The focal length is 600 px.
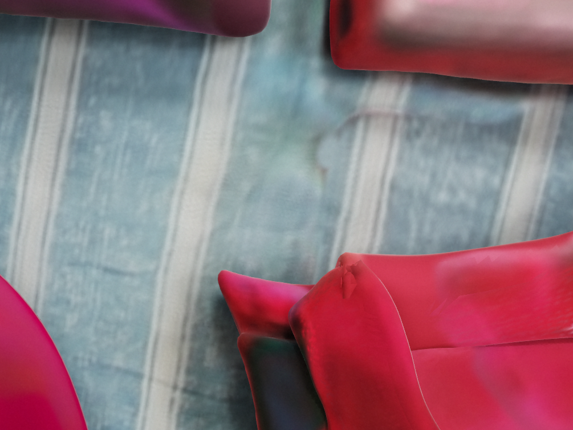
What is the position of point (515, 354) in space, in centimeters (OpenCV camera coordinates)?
(9.7, 5.9, 25.5)

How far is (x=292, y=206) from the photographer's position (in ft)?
0.969

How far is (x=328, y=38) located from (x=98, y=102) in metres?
0.114

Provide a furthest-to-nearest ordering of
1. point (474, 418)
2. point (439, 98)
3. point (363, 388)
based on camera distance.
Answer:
point (439, 98) > point (474, 418) > point (363, 388)

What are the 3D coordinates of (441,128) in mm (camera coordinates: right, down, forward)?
(75, -42, 291)

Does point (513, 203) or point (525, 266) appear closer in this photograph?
point (525, 266)

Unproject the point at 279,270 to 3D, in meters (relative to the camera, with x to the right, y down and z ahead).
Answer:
(-0.004, 0.028, 0.300)

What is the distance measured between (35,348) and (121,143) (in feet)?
0.334

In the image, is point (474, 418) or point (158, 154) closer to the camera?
point (474, 418)

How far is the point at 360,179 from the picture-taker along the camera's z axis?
0.967ft

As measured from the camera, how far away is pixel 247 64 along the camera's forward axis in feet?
0.939

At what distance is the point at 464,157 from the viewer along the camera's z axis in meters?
0.293

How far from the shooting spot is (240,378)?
12.08 inches

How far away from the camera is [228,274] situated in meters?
0.271

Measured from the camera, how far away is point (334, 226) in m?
0.298

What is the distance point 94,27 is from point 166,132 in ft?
0.194

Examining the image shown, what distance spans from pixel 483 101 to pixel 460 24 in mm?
60

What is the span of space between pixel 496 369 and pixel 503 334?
17 mm

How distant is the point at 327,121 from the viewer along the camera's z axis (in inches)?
11.44

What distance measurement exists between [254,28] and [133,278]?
134 millimetres

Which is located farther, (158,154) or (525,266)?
(158,154)

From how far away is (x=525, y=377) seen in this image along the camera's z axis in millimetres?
256

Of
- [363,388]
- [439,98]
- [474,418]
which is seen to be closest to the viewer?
[363,388]
